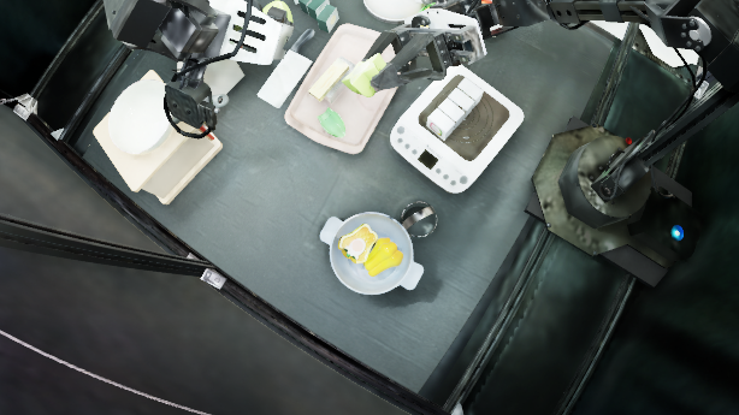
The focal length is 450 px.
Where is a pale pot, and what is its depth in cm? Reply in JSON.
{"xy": [396, 277], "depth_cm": 65.8}
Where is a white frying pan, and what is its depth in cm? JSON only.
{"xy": [134, 107], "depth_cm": 64.8}
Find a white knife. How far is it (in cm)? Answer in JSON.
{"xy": [281, 90], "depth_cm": 76.4}
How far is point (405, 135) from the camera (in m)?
0.704
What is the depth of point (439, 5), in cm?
49.5
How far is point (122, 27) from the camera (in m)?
0.308
